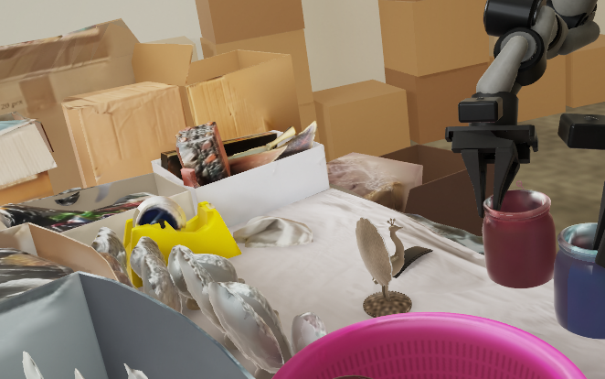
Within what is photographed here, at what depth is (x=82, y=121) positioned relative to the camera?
1339 mm

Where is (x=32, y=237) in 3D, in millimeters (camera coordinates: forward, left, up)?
(1070, 426, -76)

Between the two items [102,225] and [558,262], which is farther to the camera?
[102,225]

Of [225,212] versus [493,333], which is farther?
[225,212]

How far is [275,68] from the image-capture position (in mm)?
1628

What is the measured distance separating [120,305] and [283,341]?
193 millimetres

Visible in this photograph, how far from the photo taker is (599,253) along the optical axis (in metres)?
0.629

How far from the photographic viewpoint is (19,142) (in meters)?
1.277

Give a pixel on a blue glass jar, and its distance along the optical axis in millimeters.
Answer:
(586, 308), 656 millimeters

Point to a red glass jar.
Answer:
(514, 253)

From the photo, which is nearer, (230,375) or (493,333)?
(230,375)

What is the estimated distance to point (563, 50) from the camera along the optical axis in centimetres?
98.7

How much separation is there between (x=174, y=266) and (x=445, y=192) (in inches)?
30.82

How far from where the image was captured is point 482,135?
0.774m

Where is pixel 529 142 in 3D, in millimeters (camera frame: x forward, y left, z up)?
(797, -272, 56)

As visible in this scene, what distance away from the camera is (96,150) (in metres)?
1.367

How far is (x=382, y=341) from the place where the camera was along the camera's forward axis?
0.735 meters

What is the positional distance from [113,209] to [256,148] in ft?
1.043

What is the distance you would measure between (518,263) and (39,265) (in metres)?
0.640
